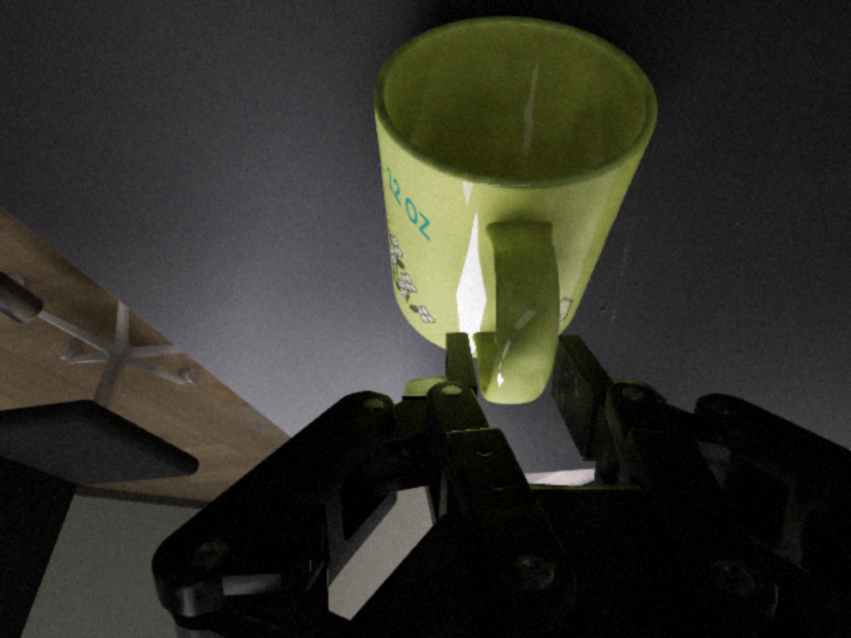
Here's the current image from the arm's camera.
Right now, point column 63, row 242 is 25 cm from the gripper tips.
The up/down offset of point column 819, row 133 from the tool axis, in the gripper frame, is 7 cm up.
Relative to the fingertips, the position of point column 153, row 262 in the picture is higher.
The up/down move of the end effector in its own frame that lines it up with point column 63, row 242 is 1 cm up.
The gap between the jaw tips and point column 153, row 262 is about 22 cm.
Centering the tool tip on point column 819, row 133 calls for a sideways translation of 14 cm right.
